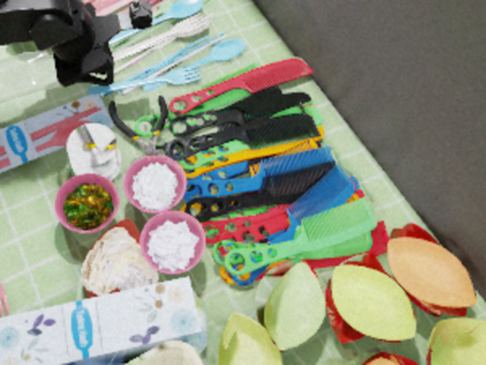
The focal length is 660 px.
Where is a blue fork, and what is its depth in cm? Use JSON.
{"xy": [172, 77], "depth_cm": 94.1}
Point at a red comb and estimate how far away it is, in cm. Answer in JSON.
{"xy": [221, 224], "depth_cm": 82.1}
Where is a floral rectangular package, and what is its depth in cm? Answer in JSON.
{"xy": [28, 352], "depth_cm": 70.1}
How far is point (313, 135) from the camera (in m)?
0.89
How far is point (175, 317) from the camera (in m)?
0.73
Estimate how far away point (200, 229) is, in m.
0.78
